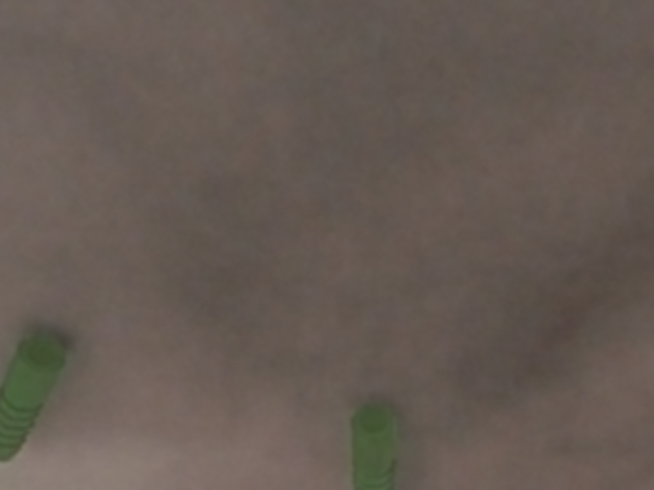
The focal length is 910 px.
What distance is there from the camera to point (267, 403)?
0.398 ft

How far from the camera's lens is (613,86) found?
0.08m

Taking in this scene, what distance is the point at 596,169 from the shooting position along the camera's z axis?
0.09m

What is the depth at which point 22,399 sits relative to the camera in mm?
115

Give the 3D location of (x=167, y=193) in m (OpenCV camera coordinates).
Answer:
(-0.017, -0.005, 0.097)

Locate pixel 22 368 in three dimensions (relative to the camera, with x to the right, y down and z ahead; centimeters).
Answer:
(-3.6, 1.5, 11.1)

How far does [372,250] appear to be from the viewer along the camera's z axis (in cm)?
10.0

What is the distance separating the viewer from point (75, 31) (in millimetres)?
84

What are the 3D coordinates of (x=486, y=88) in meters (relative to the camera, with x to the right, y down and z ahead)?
(0.015, -0.014, 0.084)

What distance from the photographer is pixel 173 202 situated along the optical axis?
0.10 meters

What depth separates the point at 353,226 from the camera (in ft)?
0.32

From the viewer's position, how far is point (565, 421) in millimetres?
119
